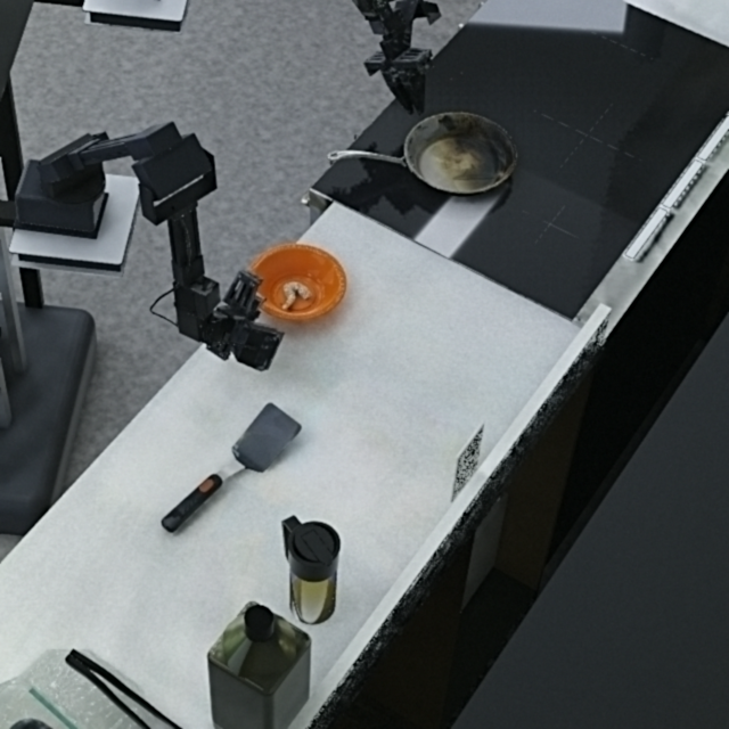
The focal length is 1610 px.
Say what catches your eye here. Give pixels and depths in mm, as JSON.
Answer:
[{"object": "pan", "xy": [448, 146], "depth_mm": 3008}, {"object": "dark utensil", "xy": [267, 428], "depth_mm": 2579}, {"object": "orange bowl", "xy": [303, 269], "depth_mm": 2799}, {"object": "lidded liquid container", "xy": [318, 607], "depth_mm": 2351}]

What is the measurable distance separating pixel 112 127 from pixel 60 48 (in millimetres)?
342

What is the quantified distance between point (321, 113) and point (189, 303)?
1952 mm

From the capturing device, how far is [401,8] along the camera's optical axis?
9.598ft

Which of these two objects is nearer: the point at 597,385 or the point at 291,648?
the point at 291,648

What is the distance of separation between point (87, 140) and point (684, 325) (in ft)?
5.11

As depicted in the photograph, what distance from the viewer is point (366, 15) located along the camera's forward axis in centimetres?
287.4

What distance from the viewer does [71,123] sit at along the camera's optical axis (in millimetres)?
4237

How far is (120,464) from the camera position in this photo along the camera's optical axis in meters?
2.55

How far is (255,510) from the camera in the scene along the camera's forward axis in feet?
8.24

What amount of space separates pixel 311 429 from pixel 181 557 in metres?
0.31

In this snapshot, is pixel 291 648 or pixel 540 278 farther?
pixel 540 278

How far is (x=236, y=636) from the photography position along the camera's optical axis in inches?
82.39

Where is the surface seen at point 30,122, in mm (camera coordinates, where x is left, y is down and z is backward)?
(876, -635, -4233)

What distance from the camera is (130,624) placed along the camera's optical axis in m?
2.38

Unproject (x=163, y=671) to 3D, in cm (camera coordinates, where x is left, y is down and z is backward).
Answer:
(29.1, 44.5, -233.8)

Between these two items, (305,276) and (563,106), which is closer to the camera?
(305,276)

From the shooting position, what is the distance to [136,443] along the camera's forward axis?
8.459 feet
